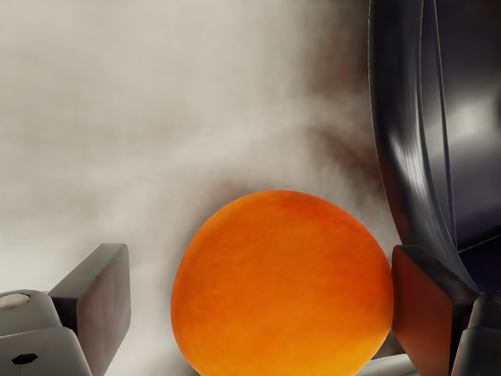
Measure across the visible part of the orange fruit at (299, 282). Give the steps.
True size ~ 5.2 cm
Edge pixels: (173, 282), (392, 282)
Apparent size = 392 - 173 = 219 px
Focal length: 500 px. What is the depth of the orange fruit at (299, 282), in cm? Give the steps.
Distance from the camera = focal length * true size / apparent size = 500 * 5.2 / 219 = 11.9 cm
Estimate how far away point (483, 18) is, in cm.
16.5
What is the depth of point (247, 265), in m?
0.111
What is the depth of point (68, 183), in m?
0.130
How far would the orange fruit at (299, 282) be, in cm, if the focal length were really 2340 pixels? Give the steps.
Distance from the camera = focal length * true size / apparent size = 2340 * 5.2 / 219 = 55.6 cm
